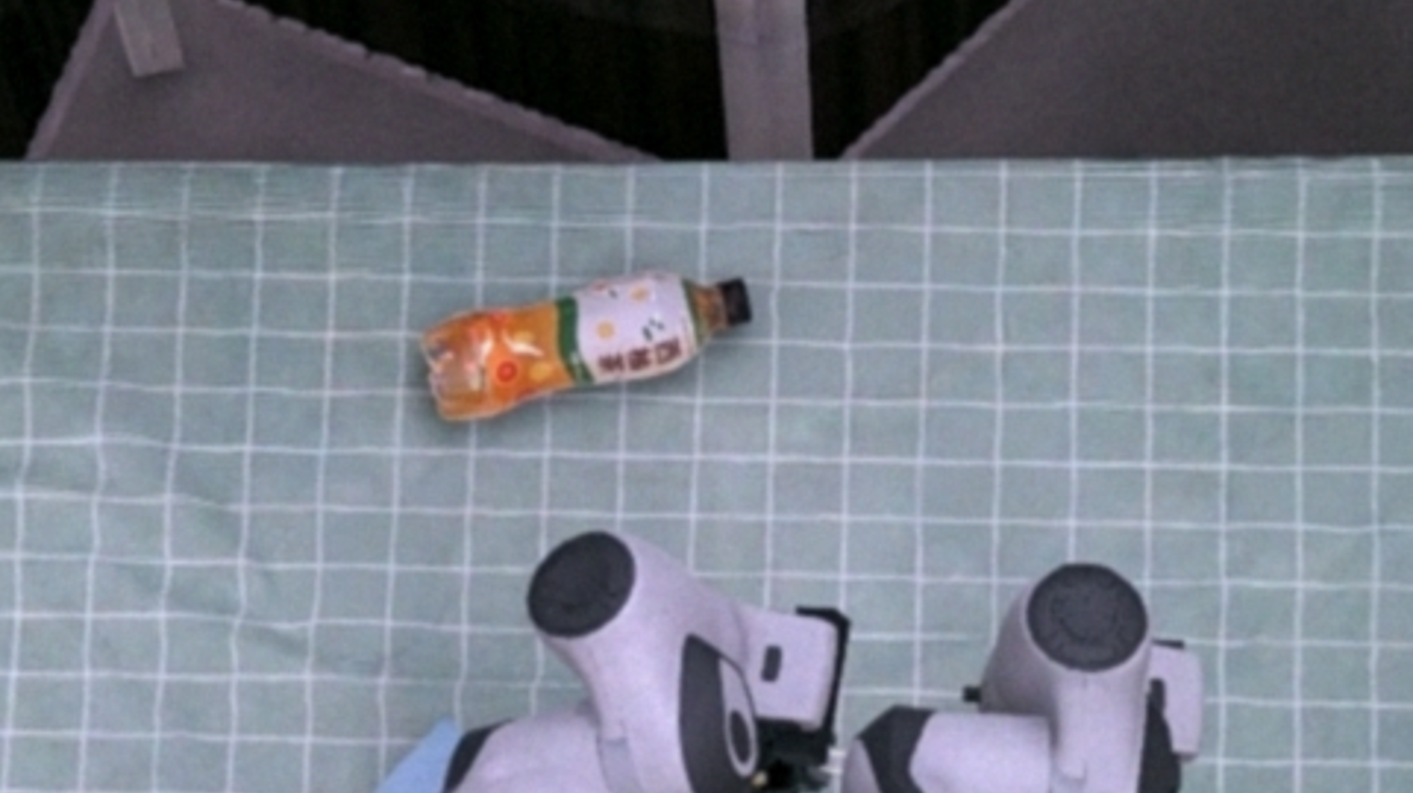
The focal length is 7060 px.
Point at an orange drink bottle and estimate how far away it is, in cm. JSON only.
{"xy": [659, 321], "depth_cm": 442.4}
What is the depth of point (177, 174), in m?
4.542
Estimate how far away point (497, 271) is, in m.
4.506
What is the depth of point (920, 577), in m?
4.435
